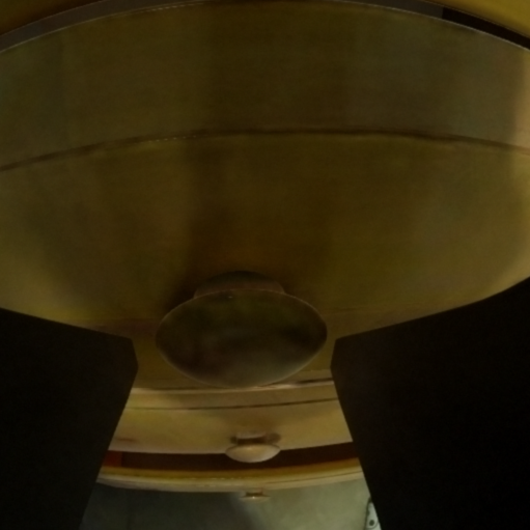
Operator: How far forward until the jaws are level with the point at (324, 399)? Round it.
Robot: 8 centimetres
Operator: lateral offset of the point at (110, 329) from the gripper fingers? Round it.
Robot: Left 4 centimetres
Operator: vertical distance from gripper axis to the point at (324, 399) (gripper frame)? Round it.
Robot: Down 11 centimetres
